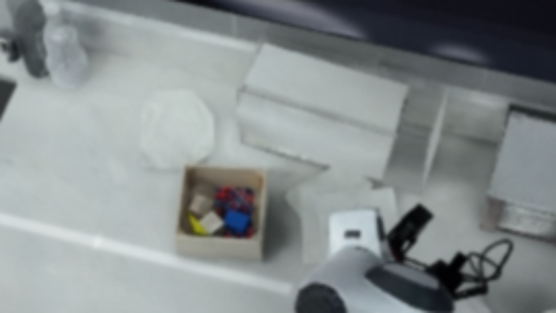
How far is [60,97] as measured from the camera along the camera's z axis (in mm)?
2024

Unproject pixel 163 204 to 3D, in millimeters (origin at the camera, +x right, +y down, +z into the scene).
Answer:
(-182, 77, 1915)

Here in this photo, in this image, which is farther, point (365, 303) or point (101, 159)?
point (101, 159)

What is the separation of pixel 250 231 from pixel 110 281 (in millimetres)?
230

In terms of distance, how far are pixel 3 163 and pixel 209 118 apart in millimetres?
345

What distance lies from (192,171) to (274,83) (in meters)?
0.193

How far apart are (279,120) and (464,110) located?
310 mm

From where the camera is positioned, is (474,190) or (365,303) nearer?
(365,303)

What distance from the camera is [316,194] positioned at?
1916mm

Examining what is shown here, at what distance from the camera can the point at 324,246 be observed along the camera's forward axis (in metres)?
1.870

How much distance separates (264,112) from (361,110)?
14.4 centimetres

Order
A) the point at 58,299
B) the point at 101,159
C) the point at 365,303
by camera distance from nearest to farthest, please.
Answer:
the point at 365,303 < the point at 58,299 < the point at 101,159

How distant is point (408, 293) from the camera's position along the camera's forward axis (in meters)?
1.381

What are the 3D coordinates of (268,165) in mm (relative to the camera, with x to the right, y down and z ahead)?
(-15, 15, 1949)

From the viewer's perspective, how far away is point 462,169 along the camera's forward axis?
1.939 m

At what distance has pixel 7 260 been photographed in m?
1.868

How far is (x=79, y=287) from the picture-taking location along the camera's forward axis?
184.2cm

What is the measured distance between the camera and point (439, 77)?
188.6 centimetres

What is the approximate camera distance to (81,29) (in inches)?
79.88

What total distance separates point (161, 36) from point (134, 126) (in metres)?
0.155

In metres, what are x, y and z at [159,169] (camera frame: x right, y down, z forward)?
(-0.191, 0.022, 1.948)

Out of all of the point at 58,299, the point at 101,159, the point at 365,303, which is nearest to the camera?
the point at 365,303

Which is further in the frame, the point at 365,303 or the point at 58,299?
the point at 58,299
